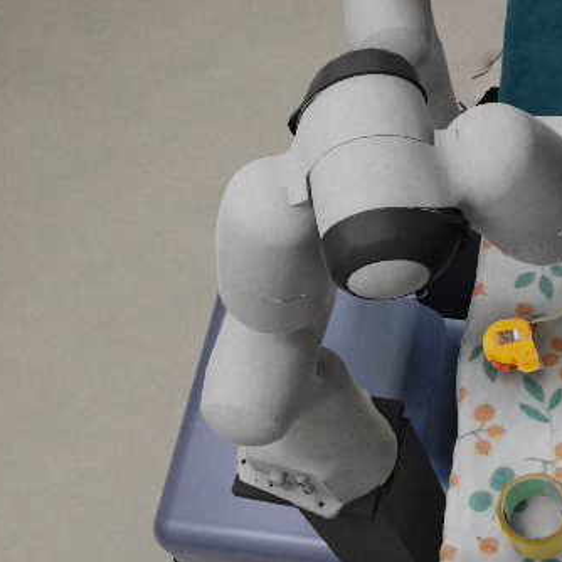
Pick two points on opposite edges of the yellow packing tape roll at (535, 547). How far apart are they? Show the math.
Actual span ≈ 10.4 cm
Edges: (528, 474), (544, 558)
Apparent span = √((544 - 528)² + (558 - 474)²) = 86 px
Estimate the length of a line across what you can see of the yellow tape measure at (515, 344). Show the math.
Actual span ≈ 6.8 cm
Edges: (483, 344), (534, 344)
Apparent span = 534 - 483 = 51 px
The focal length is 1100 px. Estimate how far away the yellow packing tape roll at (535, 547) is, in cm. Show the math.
Distance from the camera = focal length · actual span / apparent span = 1100 · 10.4 / 86 = 133.0 cm
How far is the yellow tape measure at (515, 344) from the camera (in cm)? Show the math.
Distance from the camera = focal length · actual span / apparent span = 1100 · 6.8 / 51 = 146.7 cm
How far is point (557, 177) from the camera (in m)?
0.91
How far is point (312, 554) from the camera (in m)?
1.88
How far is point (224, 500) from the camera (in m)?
1.96
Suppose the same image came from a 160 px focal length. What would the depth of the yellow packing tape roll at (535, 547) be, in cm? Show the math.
Distance from the camera = focal length · actual span / apparent span = 160 · 10.4 / 86 = 19.3 cm
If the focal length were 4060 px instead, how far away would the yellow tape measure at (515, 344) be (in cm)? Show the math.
Distance from the camera = focal length · actual span / apparent span = 4060 · 6.8 / 51 = 541.3 cm
